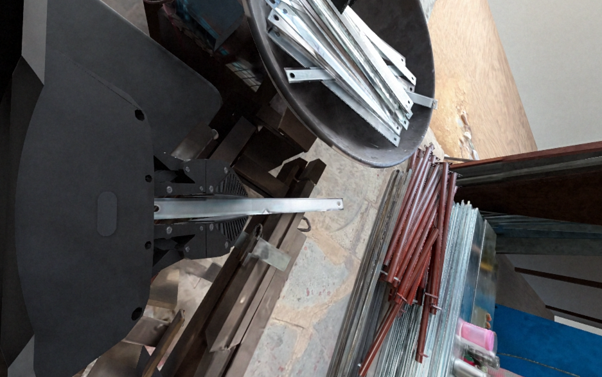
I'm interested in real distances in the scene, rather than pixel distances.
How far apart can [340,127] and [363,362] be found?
1515 mm

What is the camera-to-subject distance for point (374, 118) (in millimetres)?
286

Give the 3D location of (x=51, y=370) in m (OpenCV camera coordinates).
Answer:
(-0.057, 0.042, 0.044)

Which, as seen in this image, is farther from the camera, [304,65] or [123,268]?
[304,65]

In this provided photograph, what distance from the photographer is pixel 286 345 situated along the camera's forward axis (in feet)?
3.111

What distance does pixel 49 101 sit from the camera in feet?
0.155

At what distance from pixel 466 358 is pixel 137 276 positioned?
2016mm

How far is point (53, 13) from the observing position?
42.1 centimetres

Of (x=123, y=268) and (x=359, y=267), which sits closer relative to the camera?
(x=123, y=268)

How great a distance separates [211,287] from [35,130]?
0.961ft

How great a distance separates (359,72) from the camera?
27.2 centimetres

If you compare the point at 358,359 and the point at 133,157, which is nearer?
the point at 133,157

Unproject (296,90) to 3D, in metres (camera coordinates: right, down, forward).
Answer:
(-0.004, -0.139, 0.276)

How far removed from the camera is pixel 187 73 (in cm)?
53.8

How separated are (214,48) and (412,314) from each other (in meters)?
1.933

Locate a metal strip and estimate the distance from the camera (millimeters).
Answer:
(338, 20), 255 millimeters

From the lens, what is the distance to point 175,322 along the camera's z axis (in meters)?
0.181

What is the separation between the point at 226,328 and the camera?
20.3 cm
